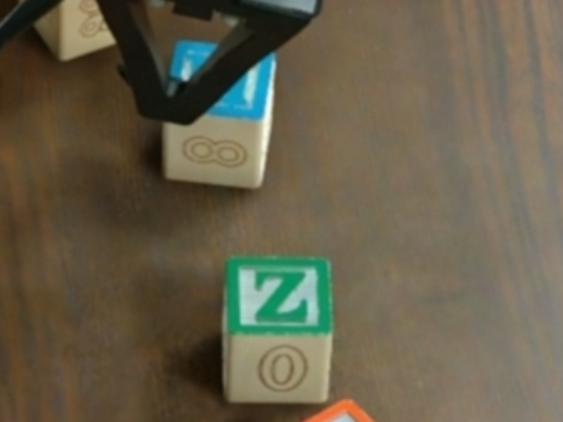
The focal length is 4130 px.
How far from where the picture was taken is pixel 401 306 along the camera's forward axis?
1.22 m

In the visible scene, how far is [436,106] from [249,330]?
13.9 cm

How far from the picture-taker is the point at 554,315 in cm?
121.5

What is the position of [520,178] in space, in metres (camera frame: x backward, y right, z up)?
(-1.253, 0.073, 0.010)

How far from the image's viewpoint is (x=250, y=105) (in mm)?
1229

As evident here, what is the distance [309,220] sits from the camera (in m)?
1.24

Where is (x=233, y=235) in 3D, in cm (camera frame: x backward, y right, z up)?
(-123.2, -1.4, -0.7)

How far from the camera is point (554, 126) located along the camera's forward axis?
126.9 cm

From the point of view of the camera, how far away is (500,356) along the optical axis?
120.3cm

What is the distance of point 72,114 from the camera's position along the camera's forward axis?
126.4cm

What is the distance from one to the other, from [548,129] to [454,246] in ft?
0.19

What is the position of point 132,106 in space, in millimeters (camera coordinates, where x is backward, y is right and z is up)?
(-1268, -46, 32)

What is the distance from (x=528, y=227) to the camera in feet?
4.07

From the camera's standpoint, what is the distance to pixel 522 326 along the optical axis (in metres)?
1.21
